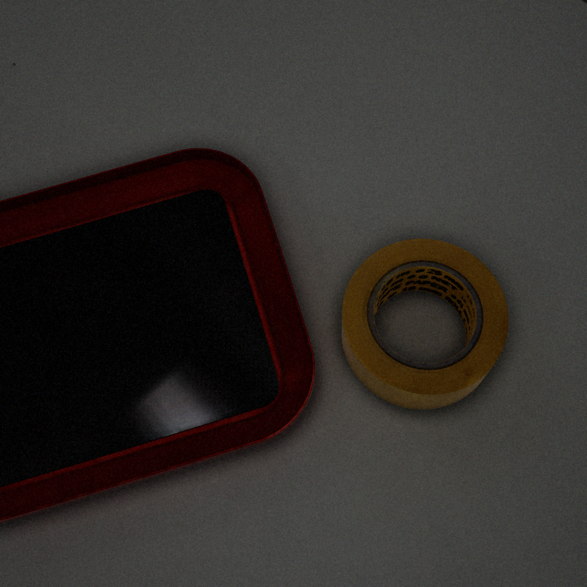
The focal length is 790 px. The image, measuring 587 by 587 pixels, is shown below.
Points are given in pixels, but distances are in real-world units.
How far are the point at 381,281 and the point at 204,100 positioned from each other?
0.09 metres

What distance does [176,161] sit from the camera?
0.23m

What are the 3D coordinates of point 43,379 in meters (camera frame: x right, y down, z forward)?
(-0.068, 0.024, 0.216)

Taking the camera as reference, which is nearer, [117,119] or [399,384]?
[399,384]

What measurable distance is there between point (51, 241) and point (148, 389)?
54mm

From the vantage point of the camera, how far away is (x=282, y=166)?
0.24 m

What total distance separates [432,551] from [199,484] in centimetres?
6.2

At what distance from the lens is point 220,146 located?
9.51 inches

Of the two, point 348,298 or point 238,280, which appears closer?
point 348,298

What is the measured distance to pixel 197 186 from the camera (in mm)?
235

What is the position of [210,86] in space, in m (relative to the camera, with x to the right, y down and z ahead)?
(-0.026, -0.065, 0.249)

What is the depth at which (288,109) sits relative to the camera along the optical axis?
0.24m

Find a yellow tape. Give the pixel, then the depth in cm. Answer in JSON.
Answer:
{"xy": [446, 379], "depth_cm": 19.5}

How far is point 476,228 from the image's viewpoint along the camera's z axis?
228 mm

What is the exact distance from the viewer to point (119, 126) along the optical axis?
0.806ft

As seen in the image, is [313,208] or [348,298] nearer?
[348,298]

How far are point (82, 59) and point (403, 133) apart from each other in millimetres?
106

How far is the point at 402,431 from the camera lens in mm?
209
